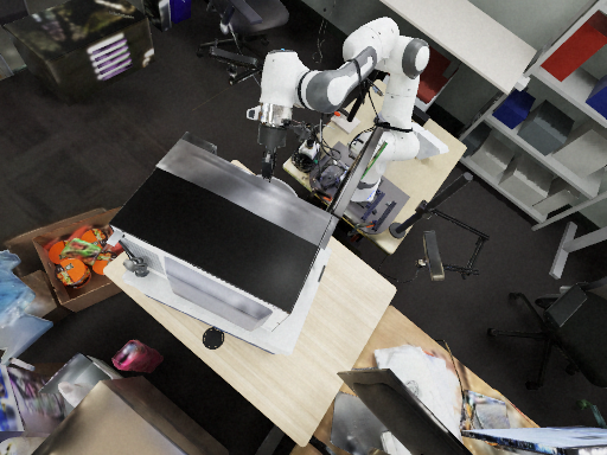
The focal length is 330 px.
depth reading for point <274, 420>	1.12 m
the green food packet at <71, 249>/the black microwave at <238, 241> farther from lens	The green food packet
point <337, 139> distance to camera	1.75 m
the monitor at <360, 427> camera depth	1.21 m
